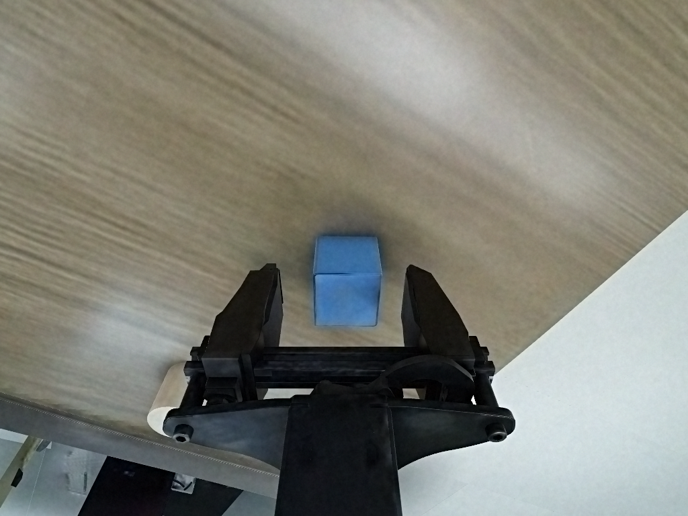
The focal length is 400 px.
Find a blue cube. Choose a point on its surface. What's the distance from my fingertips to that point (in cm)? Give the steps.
Where the fingertips would meet: pixel (342, 287), depth: about 17.2 cm
Blue cube: pixel (336, 267), depth: about 16.6 cm
Forward = object depth - fingertip depth = 16.6 - 17.2 = -0.6 cm
Right of the fingertips: about -0.2 cm
Down from the fingertips: about -0.9 cm
Total distance = sqrt(forward^2 + right^2 + down^2) = sqrt((-0.6)^2 + (-0.2)^2 + (-0.9)^2) = 1.1 cm
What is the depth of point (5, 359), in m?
0.234
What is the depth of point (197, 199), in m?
0.177
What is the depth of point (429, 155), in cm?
16.5
